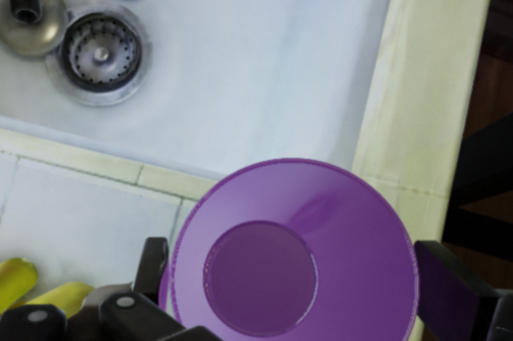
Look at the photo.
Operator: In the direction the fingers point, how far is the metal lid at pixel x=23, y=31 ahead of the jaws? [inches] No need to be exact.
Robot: 15 in
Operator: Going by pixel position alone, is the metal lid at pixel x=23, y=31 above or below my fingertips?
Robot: above
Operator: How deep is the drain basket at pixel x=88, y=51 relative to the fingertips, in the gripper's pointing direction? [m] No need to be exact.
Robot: 0.42 m
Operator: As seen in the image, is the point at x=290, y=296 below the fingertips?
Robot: yes
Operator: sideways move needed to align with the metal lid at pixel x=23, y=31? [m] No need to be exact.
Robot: 0.20 m to the left
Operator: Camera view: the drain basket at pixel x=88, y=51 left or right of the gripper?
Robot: left
